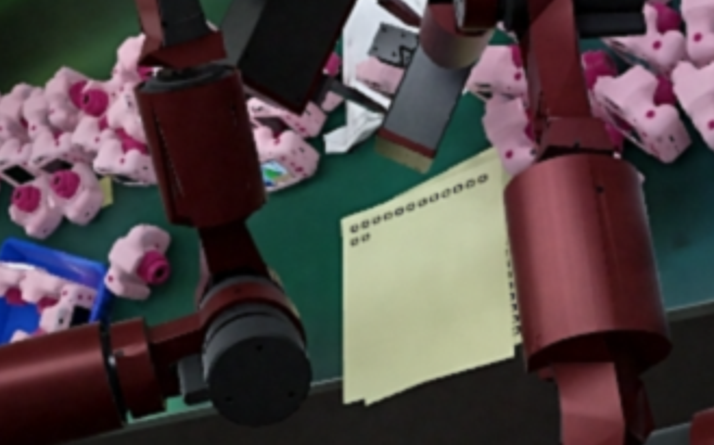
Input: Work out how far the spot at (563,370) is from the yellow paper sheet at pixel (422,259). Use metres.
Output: 0.515 m
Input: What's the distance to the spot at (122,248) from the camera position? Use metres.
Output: 1.267 m
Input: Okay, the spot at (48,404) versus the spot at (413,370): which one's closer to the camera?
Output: the spot at (48,404)
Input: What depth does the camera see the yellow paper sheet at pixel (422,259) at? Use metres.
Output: 1.033 m
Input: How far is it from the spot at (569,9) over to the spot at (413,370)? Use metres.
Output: 0.468 m
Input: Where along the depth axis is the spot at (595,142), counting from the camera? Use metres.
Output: 0.563 m
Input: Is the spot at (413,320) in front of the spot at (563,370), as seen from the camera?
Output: no
